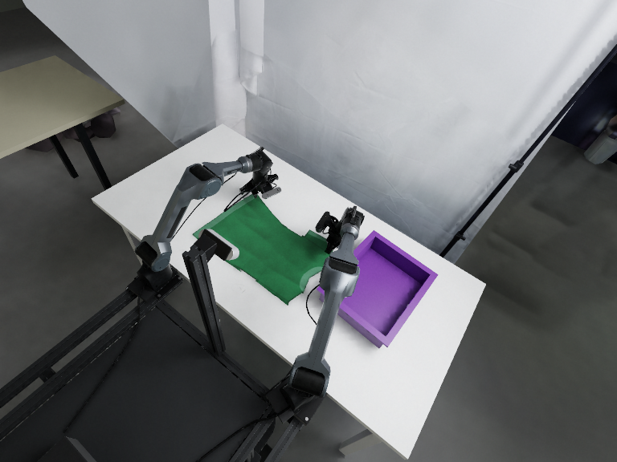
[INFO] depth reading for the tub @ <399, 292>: 1.22 m
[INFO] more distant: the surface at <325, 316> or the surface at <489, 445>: the surface at <489, 445>
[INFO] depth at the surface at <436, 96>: 1.23 m
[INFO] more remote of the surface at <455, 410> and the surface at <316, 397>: the surface at <455, 410>
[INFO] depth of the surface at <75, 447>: 0.81 m
